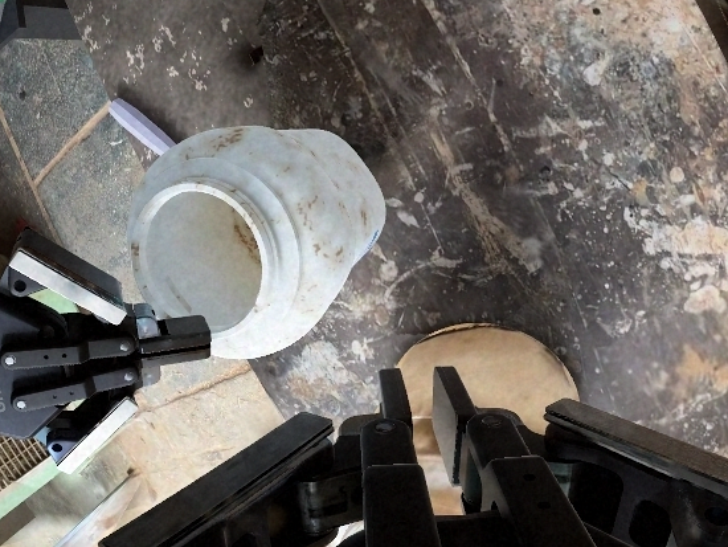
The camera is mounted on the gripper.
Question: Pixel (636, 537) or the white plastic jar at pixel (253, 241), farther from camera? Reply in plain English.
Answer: The white plastic jar at pixel (253, 241) is deeper.

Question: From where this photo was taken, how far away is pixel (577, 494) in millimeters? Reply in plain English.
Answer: Looks like 112 mm.

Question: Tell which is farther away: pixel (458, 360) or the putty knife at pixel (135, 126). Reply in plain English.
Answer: It's the putty knife at pixel (135, 126).

